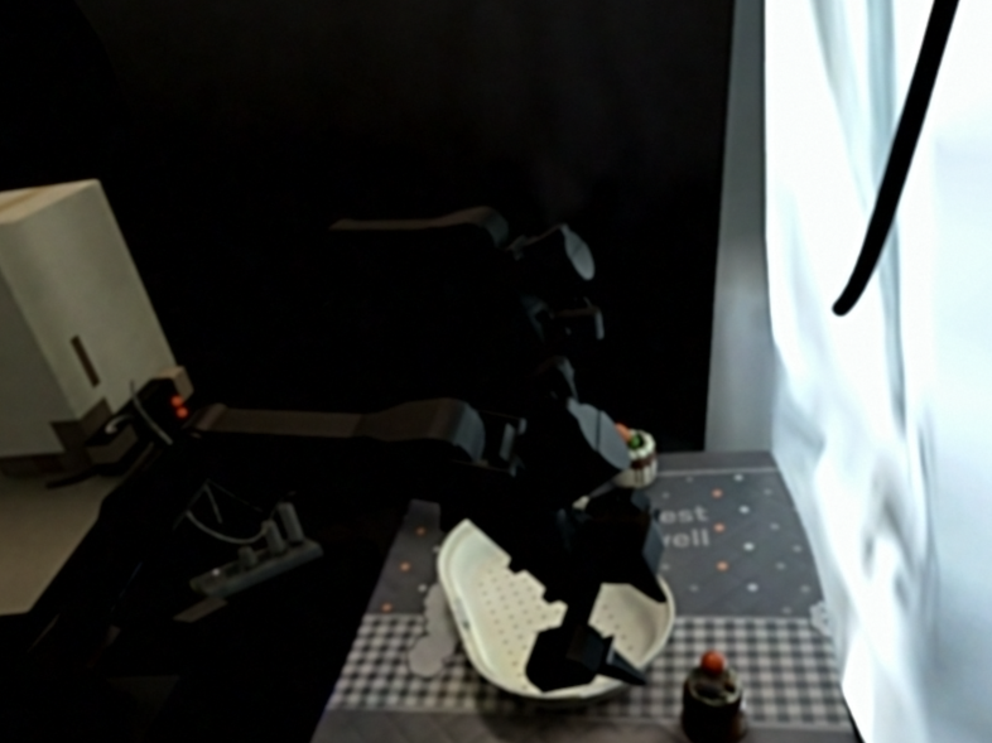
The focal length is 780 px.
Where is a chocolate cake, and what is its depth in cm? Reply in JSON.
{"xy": [707, 727], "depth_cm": 69.6}
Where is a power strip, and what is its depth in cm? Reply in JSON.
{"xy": [275, 559], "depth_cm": 147.7}
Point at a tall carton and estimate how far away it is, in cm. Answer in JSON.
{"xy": [28, 297], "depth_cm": 121.0}
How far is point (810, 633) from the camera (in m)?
0.80
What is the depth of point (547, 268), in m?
0.87
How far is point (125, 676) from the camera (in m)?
0.89
